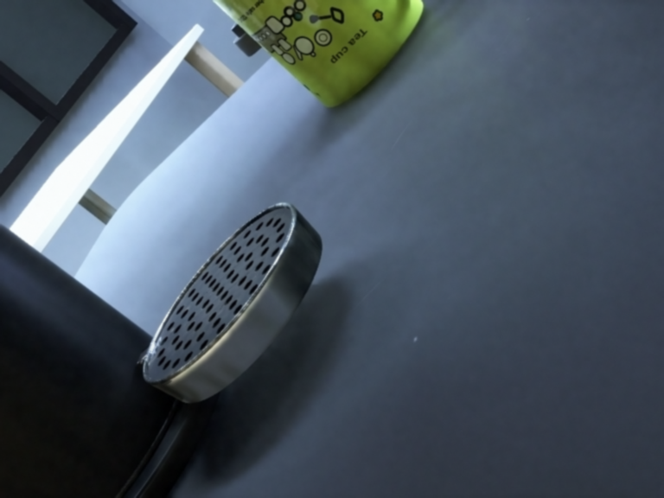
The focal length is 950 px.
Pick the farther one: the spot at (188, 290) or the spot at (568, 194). the spot at (188, 290)
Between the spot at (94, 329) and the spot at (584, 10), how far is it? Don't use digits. two hundred thirty-six millimetres
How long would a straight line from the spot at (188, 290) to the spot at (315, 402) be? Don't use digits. one hundred eight millimetres
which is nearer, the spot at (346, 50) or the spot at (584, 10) the spot at (584, 10)
